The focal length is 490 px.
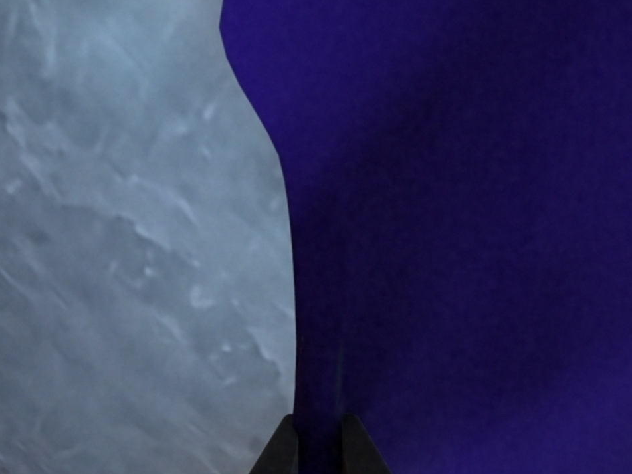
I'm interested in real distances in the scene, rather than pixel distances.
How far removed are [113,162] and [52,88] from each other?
0.042 meters

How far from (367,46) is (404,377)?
0.074 metres

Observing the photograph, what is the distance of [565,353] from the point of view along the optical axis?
13.3 centimetres

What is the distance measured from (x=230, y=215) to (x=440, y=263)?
0.136 m

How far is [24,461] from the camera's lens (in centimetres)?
32.5

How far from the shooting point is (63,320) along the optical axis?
0.275 m

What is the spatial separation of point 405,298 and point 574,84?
0.057 metres

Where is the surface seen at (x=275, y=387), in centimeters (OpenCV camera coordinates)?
(-2.1, 7.8, 25.7)

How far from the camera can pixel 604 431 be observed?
0.149 meters

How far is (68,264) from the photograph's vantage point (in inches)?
10.25

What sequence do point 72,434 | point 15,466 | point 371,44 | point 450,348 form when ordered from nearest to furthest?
point 371,44
point 450,348
point 72,434
point 15,466

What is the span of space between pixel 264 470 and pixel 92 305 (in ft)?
0.714

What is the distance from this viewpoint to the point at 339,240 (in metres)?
0.103

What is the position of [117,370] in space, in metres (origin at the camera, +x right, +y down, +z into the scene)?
(-0.112, 0.075, 0.278)

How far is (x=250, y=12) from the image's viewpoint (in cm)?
8.7

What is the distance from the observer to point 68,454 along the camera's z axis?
313 mm

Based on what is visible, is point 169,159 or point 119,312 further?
point 119,312

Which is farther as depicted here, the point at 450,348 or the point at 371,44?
the point at 450,348

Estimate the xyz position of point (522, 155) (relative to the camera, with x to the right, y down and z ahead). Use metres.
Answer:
(0.046, -0.018, 0.110)

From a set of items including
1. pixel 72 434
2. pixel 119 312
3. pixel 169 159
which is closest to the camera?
pixel 169 159

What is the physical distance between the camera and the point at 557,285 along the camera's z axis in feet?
0.405

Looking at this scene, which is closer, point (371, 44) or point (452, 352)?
point (371, 44)

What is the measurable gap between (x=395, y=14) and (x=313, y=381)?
7.0 centimetres
